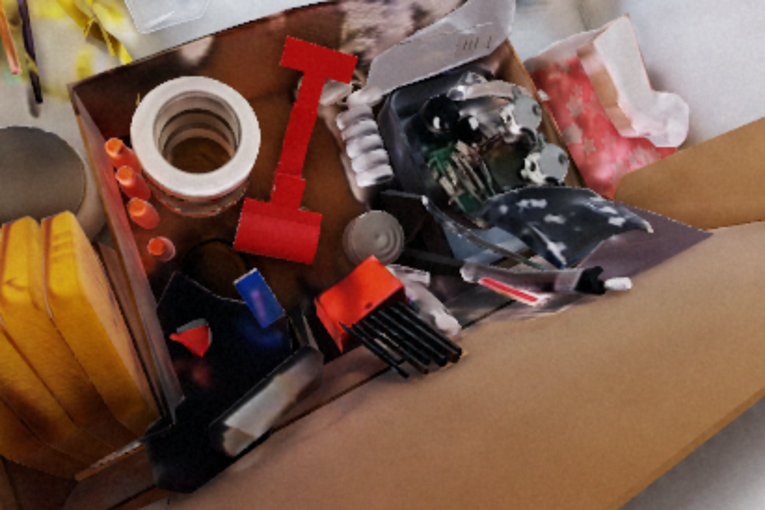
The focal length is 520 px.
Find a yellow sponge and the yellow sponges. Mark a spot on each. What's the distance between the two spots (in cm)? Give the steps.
Yellow sponge: pixel (34, 317), depth ≈ 22.2 cm
Yellow sponges: pixel (101, 335), depth ≈ 23.8 cm
Difference in the image plane ≈ 2.3 cm
Depth difference = 23.8 - 22.2 = 1.6 cm
Distance = sqrt(difference in the image plane^2 + depth difference^2) = sqrt(2.3^2 + 1.6^2) = 2.8 cm
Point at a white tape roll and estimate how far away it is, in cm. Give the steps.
Location: (175, 101)
Opposite edges: (150, 92), (241, 183)
Size in pixels = sqrt((241 - 150)^2 + (183 - 92)^2) = 129 px
Physical size ≈ 7.7 cm
Depth = focal length * physical size / size in pixels = 520 * 7.7 / 129 = 31.0 cm
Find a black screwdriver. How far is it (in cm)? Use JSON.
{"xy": [25, 15], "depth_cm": 35.6}
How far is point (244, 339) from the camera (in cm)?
34.3
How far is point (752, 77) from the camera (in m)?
0.398
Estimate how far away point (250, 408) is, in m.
0.271
